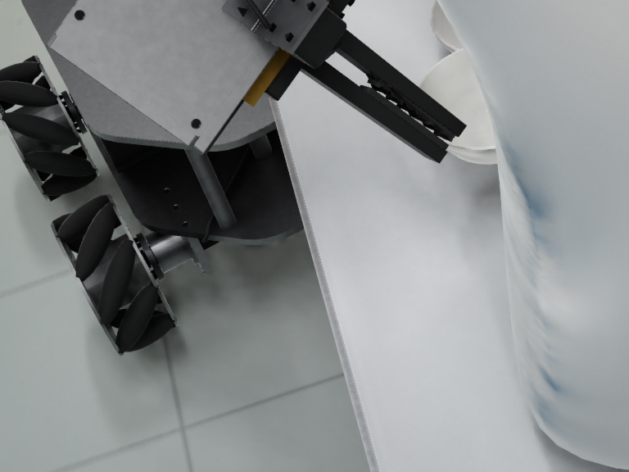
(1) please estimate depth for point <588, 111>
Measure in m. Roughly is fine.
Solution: 0.5 m
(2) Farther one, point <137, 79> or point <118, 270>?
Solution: Point <118, 270>
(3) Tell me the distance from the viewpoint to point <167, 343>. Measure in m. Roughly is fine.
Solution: 1.9 m
